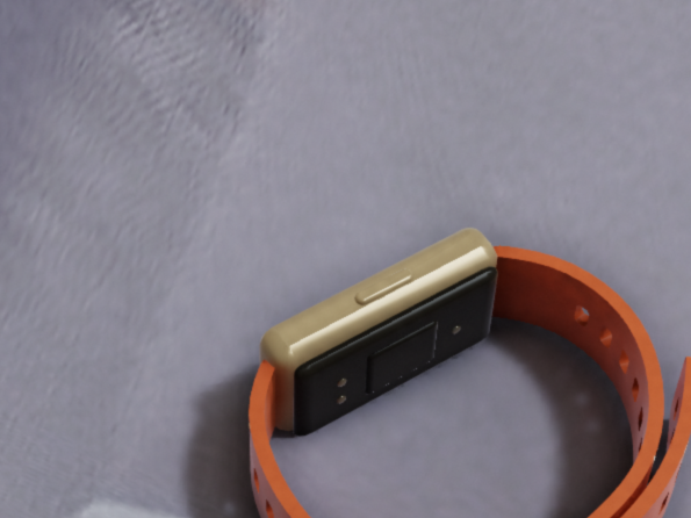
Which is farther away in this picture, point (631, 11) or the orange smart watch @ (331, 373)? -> Point (631, 11)
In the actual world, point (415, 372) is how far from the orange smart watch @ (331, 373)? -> 22 millimetres
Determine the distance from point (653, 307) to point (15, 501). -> 116 millimetres
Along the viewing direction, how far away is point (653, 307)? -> 336 millimetres
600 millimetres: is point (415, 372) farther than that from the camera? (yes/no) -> No
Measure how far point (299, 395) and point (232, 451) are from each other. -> 16 millimetres
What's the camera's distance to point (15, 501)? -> 304 millimetres
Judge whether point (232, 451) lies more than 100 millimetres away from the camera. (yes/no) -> Yes
